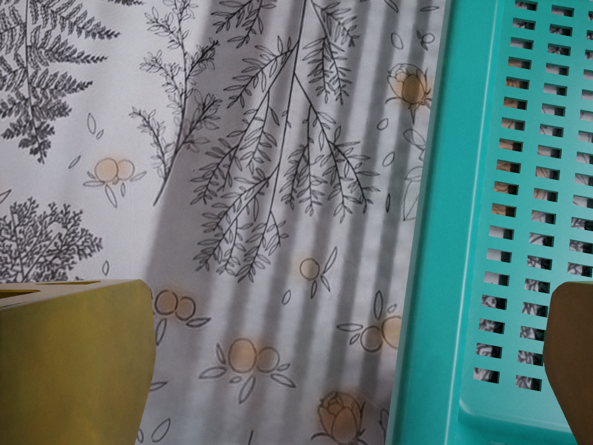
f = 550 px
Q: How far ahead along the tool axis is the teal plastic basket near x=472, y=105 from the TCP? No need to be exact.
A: 0.05 m
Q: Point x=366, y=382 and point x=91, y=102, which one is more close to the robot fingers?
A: point x=366, y=382
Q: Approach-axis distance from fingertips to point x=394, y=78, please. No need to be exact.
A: 0.17 m
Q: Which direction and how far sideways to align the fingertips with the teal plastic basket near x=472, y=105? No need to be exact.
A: 0.03 m right
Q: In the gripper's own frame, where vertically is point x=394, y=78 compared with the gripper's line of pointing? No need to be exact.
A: 0.02 m up
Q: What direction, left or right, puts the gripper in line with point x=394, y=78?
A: right
